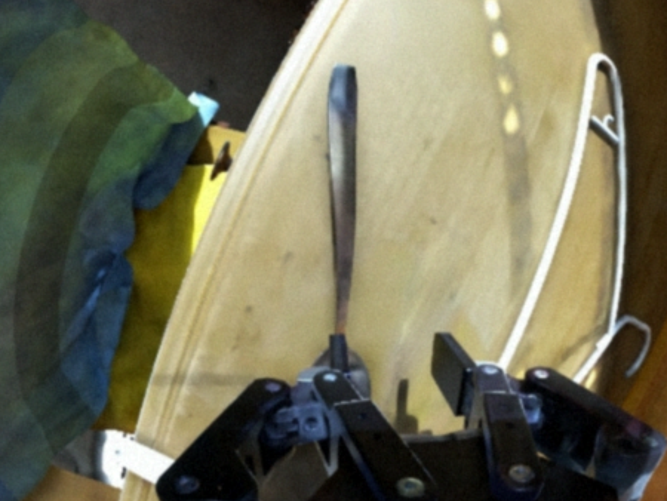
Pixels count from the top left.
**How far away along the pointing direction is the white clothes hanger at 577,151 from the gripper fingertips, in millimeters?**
74 mm along the approach axis.

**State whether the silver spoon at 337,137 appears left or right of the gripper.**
Left!

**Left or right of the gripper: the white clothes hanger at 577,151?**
It's right for the white clothes hanger at 577,151.

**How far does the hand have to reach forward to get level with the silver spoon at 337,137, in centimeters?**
Approx. 3.2 cm.

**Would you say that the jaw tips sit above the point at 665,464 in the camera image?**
Yes.

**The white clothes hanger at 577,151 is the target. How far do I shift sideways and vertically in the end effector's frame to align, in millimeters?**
The alignment correction needed for the white clothes hanger at 577,151 in the gripper's own frame is 146 mm to the right and 106 mm up.

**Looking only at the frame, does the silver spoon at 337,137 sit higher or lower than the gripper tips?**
The silver spoon at 337,137 is higher in the frame.

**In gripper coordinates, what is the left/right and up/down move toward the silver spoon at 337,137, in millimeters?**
It's 23 mm to the left and 97 mm up in the gripper's frame.

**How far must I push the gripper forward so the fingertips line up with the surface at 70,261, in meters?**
Roughly 0.203 m.

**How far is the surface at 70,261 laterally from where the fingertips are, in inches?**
I'd say 12.1 in to the left.

